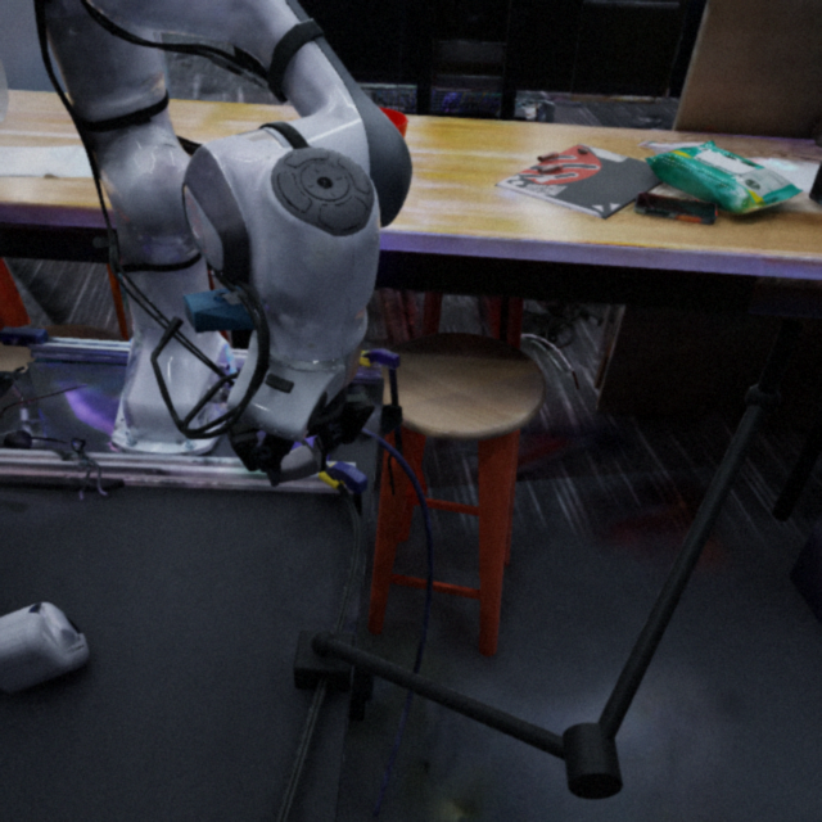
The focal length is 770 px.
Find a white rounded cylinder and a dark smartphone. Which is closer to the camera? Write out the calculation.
White rounded cylinder: pixel (55, 646), depth ≈ 76.5 cm
Dark smartphone: pixel (687, 209), depth ≈ 132.0 cm
Depths: 76.5 < 132.0
Closer: white rounded cylinder
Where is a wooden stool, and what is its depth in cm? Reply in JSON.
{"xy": [488, 412], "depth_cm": 137.8}
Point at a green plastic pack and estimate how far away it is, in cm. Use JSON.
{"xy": [759, 186], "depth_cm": 132.9}
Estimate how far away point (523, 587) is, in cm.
188.7
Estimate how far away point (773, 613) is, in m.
1.848
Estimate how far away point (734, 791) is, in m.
1.510
